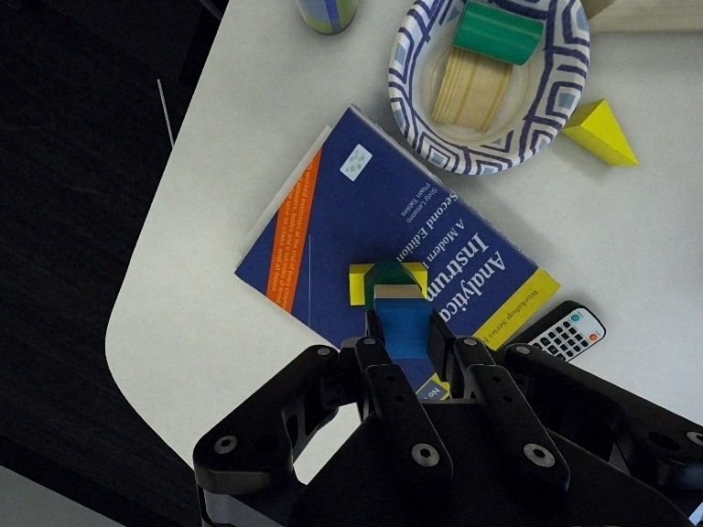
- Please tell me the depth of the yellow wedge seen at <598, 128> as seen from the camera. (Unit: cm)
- 24.4 cm.
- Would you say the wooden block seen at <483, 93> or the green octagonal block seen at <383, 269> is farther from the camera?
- My answer is the wooden block.
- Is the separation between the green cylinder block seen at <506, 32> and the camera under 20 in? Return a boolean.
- true
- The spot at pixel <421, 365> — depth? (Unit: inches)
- Maybe 11.5 in.
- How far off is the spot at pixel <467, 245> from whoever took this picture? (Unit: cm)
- It's about 26.2 cm away.
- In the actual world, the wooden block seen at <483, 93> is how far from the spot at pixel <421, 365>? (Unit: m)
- Approximately 0.251 m.
